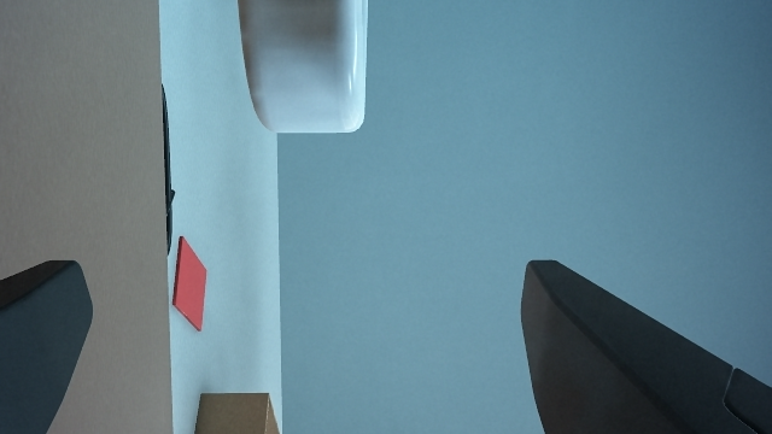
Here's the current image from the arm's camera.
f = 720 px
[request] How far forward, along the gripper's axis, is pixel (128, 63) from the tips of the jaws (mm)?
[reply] 381 mm.
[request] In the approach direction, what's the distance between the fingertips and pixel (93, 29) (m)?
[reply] 0.335 m.
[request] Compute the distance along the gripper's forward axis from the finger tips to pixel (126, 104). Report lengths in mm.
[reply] 360 mm.
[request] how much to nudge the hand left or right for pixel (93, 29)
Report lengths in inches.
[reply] 6.4 in left.
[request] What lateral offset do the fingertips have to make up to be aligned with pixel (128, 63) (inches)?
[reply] 6.4 in left.
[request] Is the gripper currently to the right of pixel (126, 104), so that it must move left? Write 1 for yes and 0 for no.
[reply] 1
